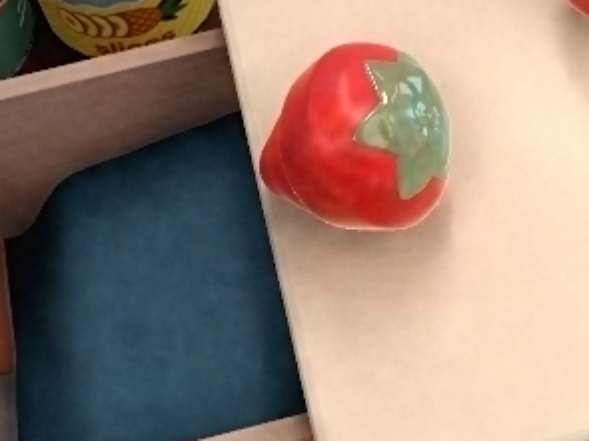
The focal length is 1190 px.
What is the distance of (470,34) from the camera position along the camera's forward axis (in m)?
0.283

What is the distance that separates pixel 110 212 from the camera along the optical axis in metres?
0.334

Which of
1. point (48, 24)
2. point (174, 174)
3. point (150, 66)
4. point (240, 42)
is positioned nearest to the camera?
point (240, 42)

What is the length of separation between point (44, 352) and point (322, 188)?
135 mm

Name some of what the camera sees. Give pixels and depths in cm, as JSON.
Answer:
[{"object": "red strawberry", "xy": [386, 138], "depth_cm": 23.1}]

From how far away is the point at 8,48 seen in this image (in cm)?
40.4

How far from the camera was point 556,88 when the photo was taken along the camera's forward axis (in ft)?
0.899

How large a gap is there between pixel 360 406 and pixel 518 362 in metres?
0.034

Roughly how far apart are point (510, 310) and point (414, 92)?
0.169 ft

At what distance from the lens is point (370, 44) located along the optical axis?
9.59 inches

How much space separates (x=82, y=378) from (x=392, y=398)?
10.5 centimetres

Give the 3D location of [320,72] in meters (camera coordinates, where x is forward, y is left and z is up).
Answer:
(0.236, -0.005, 0.029)

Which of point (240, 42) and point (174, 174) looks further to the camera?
point (174, 174)

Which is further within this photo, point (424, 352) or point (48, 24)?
point (48, 24)

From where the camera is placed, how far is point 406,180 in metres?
0.235

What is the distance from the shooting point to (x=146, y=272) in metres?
0.324

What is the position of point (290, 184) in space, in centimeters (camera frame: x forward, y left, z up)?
(24.1, 0.1, 0.7)

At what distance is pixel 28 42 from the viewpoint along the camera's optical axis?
0.416m
